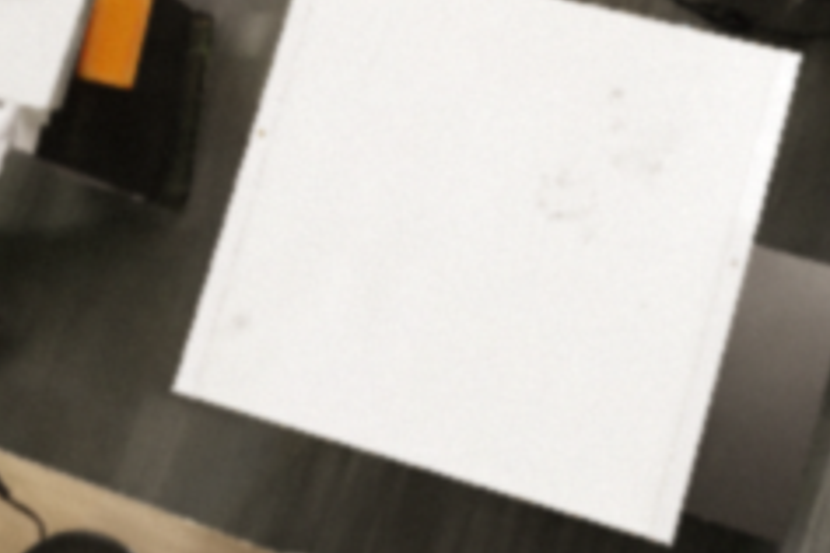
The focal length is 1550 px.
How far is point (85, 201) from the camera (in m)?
2.460
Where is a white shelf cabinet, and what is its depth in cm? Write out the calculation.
Pixel: (400, 278)
Edge pixels: (247, 150), (734, 299)
Apparent span = sqrt((734 - 247)^2 + (299 - 150)^2) = 509 px
Actual span: about 30.9 cm
Depth = focal length * actual span / apparent span = 1550 * 30.9 / 509 = 94.1 cm
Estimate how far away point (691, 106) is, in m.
0.924
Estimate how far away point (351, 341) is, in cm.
93.4
